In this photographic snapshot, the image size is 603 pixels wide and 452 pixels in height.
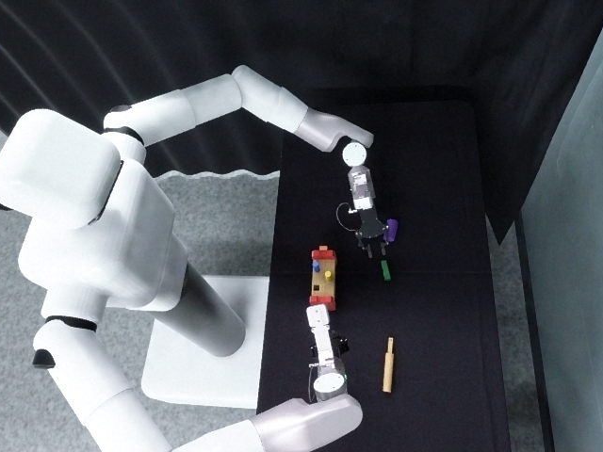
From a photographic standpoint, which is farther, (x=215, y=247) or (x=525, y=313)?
(x=215, y=247)

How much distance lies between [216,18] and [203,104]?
63.4 cm

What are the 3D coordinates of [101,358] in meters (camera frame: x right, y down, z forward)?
(-0.335, 0.222, 0.780)

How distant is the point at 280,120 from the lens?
1.116 meters

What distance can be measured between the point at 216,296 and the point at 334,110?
27.66 inches

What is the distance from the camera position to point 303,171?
1.435 metres

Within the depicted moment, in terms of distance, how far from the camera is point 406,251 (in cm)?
127.3

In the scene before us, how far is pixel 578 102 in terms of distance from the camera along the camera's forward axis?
4.466ft

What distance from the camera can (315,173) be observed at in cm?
142.6

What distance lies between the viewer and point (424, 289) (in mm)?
1221

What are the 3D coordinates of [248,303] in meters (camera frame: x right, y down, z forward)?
(-0.204, 0.299, 1.786)

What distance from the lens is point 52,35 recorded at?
1630 millimetres

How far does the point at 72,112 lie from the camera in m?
2.008

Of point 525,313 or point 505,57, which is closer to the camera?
point 505,57

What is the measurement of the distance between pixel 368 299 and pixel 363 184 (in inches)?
12.49

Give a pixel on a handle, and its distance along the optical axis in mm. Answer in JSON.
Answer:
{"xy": [388, 364], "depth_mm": 1138}

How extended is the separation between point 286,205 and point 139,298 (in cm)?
58.2

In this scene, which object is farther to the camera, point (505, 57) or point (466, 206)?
point (505, 57)
